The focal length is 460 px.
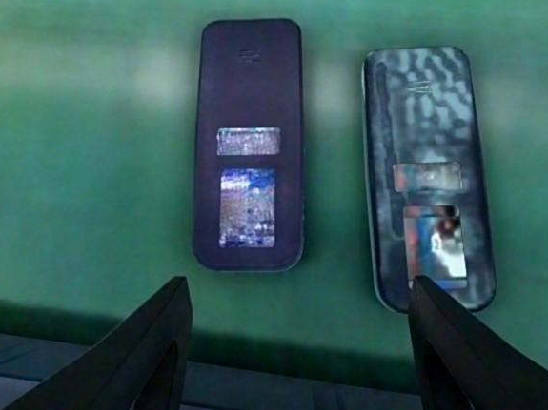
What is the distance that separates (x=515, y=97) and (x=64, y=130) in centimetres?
21.5

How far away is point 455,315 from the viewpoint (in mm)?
86

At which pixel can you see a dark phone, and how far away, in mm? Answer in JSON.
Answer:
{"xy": [403, 151], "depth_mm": 192}

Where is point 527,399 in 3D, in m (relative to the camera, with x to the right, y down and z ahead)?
(0.034, 0.026, 0.063)

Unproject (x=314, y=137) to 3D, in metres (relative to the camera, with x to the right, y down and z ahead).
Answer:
(0.019, -0.032, 0.212)

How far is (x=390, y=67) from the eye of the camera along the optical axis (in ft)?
0.652

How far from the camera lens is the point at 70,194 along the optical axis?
0.215 metres

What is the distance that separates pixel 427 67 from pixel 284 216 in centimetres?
9.1

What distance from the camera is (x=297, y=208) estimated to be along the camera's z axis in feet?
0.623

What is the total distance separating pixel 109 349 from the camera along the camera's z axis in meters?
0.077

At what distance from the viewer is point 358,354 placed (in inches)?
7.64

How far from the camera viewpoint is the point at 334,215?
20.5cm

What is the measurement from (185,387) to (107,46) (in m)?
0.168

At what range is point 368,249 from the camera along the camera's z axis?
20.1 cm

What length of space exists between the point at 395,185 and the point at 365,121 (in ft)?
0.104
